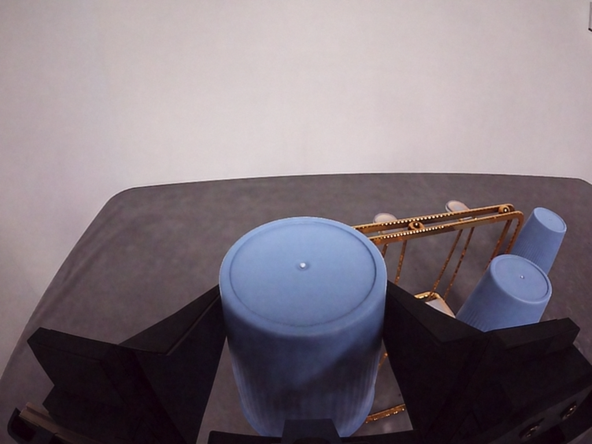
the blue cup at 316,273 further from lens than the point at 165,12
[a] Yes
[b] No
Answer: [b] No
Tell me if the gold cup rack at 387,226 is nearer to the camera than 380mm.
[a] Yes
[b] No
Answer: [a] Yes
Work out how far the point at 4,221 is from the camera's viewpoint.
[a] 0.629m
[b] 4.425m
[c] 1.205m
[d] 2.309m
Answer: [a] 0.629m
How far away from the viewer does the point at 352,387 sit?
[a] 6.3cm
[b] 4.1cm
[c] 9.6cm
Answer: [c] 9.6cm
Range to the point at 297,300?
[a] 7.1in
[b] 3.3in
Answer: [b] 3.3in
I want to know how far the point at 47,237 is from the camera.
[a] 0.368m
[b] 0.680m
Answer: [b] 0.680m
